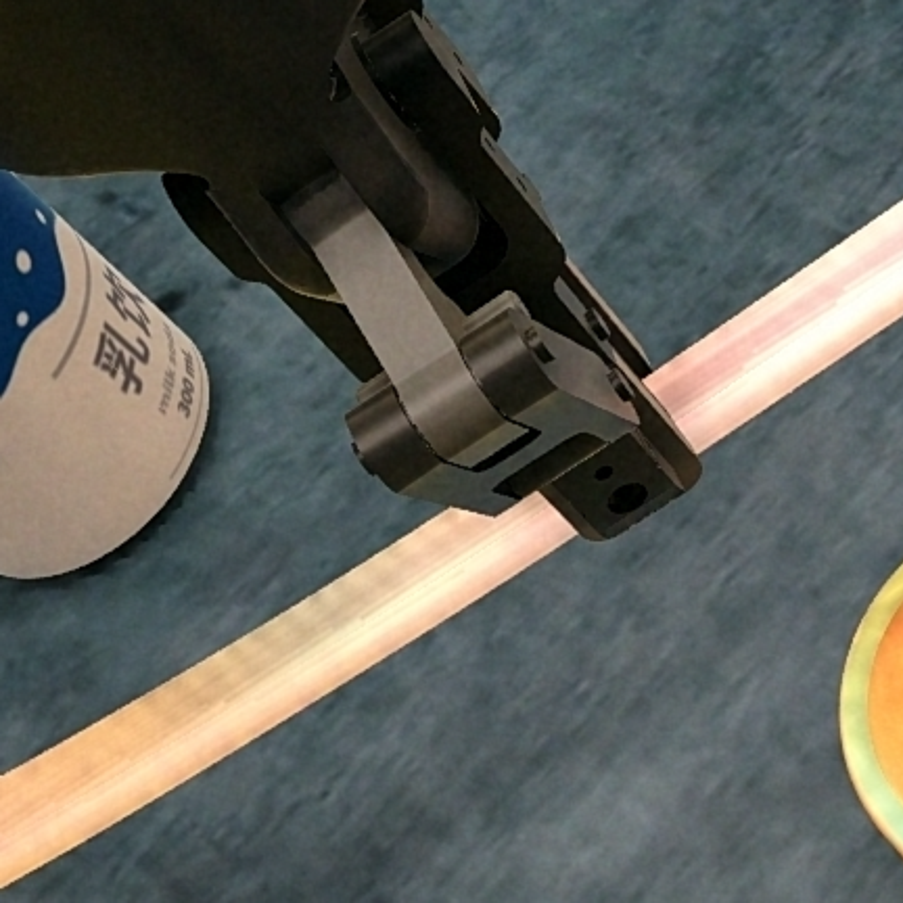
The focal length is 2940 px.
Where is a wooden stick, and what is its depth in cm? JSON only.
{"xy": [302, 663], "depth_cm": 46.2}
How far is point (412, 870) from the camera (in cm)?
55.3
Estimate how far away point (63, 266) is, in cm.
59.2
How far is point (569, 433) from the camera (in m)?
0.39
